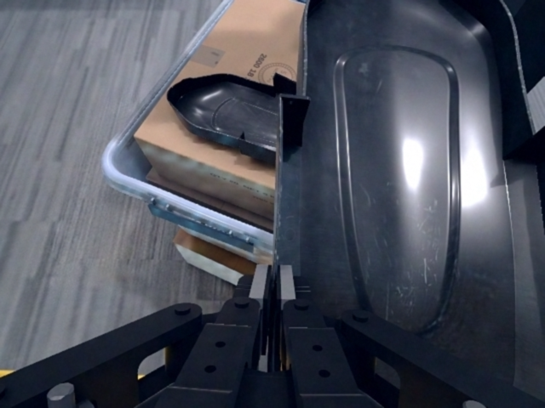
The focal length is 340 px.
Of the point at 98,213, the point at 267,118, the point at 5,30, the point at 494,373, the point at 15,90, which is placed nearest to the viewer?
the point at 494,373

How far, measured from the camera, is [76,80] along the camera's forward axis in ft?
4.503

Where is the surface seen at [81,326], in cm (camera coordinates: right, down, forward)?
(-54.8, 35.3, 97.4)

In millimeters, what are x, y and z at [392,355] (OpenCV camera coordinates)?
(31, 40, 89)

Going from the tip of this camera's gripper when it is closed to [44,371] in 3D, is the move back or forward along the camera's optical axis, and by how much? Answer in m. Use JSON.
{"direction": "back", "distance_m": 0.073}

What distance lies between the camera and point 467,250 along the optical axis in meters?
0.183

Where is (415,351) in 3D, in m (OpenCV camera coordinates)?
(0.038, 0.039, 0.089)

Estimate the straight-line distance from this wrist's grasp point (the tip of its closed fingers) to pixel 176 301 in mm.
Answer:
938

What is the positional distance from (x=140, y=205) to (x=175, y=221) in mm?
619

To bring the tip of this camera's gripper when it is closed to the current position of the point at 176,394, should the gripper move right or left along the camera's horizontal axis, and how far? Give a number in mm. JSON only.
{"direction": "left", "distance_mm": 18}

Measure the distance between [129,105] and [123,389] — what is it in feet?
4.614

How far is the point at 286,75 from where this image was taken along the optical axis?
2.007 feet

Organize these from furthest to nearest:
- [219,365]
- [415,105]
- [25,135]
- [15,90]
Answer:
[15,90]
[25,135]
[415,105]
[219,365]

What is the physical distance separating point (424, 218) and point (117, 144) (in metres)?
0.579

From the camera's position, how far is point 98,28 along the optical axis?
150.4cm

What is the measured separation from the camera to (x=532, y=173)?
184 mm

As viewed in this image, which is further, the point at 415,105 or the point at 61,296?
the point at 61,296

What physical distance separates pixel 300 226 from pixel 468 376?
0.363 ft

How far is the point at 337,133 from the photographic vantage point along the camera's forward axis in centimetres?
20.5

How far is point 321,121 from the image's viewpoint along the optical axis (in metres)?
0.205

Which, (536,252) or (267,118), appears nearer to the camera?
(536,252)

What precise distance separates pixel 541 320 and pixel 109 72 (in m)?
1.582

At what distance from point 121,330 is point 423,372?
80 mm

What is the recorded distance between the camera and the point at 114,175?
59.0 centimetres

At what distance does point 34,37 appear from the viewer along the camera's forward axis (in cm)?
147.3

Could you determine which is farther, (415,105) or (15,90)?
(15,90)

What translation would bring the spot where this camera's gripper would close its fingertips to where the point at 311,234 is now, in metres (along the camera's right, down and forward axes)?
(0.020, -0.022, 0.033)
